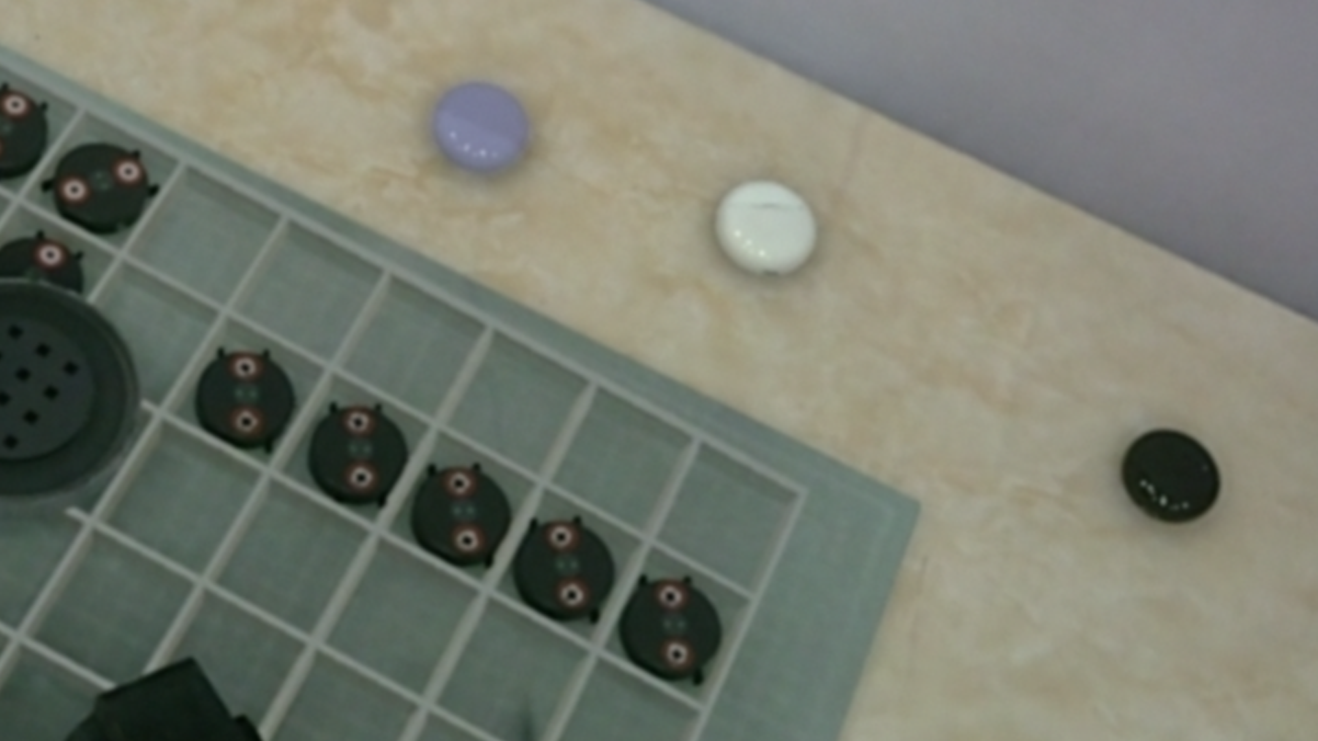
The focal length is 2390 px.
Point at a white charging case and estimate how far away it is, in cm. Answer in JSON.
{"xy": [766, 237], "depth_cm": 118.2}
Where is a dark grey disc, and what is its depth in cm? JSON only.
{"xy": [343, 448], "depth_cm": 108.1}
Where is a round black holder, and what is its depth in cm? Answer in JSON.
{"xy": [36, 351], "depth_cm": 105.5}
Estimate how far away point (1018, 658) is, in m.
1.119
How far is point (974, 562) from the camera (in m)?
1.140
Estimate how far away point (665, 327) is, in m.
1.170
